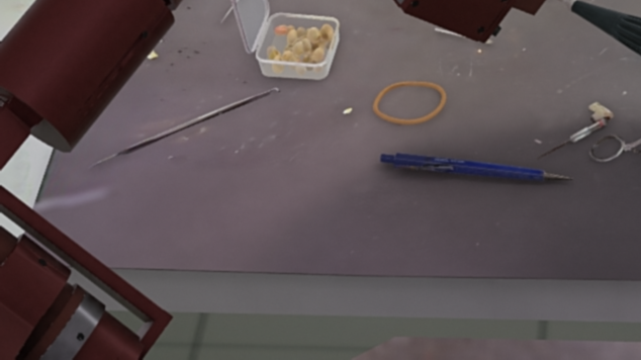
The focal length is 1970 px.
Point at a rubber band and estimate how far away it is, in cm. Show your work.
Pixel: (433, 113)
Edges: (374, 103), (444, 103)
Size in the image = 444 - 374 = 70 px
Physical size: about 5.2 cm
Distance from the camera = focal length * physical size / size in the image = 1970 * 5.2 / 70 = 146.3 cm
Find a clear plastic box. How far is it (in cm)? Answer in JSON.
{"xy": [251, 10], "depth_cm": 147.9}
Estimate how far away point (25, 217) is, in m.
1.039
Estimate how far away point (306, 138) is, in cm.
143.4
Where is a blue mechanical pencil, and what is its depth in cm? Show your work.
Pixel: (431, 165)
Edges: (380, 158), (573, 178)
Size in the image = sqrt((573 - 380)^2 + (178 - 158)^2) = 194 px
Physical size: about 13.9 cm
Distance from the camera = focal length * physical size / size in the image = 1970 * 13.9 / 194 = 141.1 cm
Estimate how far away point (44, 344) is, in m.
1.012
